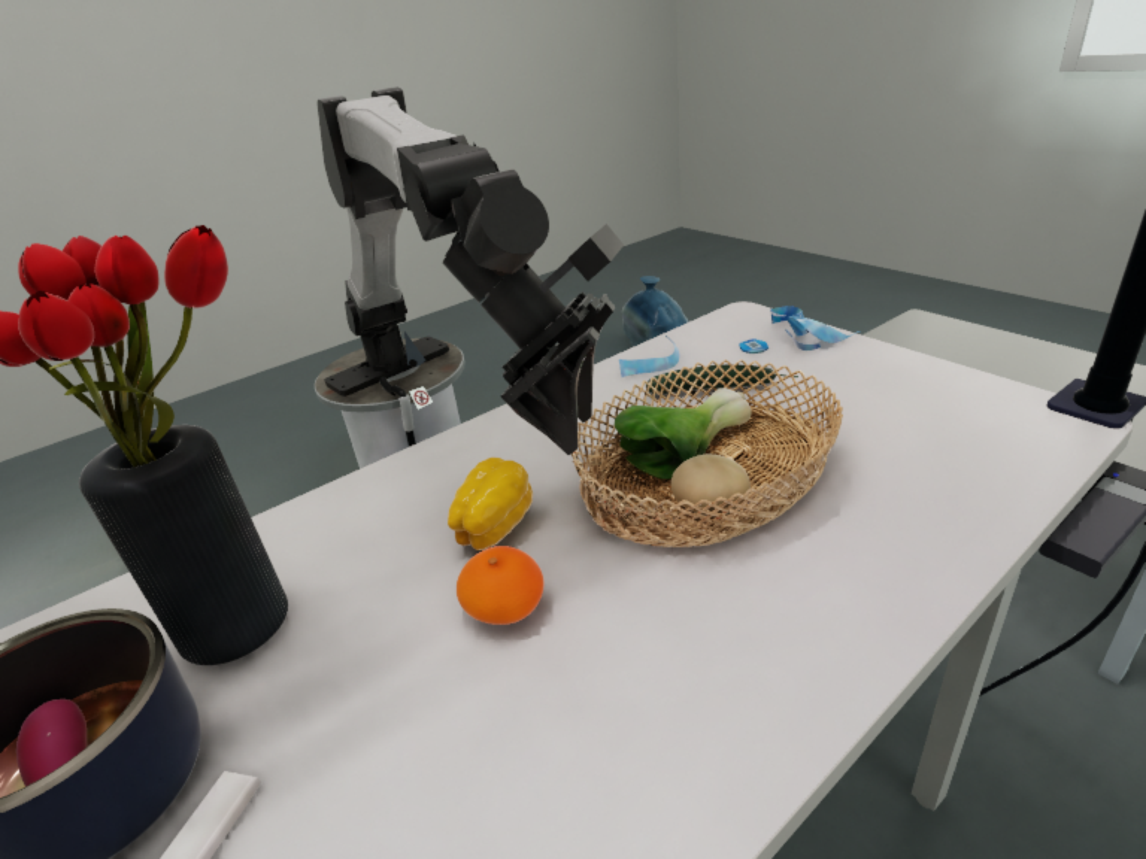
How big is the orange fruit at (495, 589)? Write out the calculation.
Actual span ≈ 7.0 cm
Edge pixels: (470, 615), (530, 556)
Span in the image = √((530 - 470)² + (615 - 556)²) = 84 px
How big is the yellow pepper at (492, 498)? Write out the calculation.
Actual span ≈ 9.5 cm
Edge pixels: (455, 536), (523, 468)
Span in the image = √((523 - 455)² + (536 - 468)²) = 96 px
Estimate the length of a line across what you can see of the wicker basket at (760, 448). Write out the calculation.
Actual span ≈ 30.1 cm
Edge pixels: (583, 499), (840, 400)
Span in the image = √((840 - 583)² + (499 - 400)²) = 275 px
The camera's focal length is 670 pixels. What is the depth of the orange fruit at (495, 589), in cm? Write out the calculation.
Depth = focal length × actual span / span in the image = 670 × 7.0 / 84 = 55.8 cm
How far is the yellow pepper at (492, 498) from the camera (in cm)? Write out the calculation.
Depth = focal length × actual span / span in the image = 670 × 9.5 / 96 = 66.3 cm
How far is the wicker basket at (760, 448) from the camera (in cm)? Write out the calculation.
Depth = focal length × actual span / span in the image = 670 × 30.1 / 275 = 73.3 cm
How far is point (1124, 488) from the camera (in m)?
0.70
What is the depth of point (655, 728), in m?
0.49
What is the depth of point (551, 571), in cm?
63.6
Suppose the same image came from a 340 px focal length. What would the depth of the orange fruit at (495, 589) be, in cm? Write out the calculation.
Depth = focal length × actual span / span in the image = 340 × 7.0 / 84 = 28.3 cm
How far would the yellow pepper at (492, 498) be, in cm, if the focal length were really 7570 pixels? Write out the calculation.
Depth = focal length × actual span / span in the image = 7570 × 9.5 / 96 = 749.1 cm
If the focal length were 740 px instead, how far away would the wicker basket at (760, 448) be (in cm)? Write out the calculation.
Depth = focal length × actual span / span in the image = 740 × 30.1 / 275 = 81.0 cm
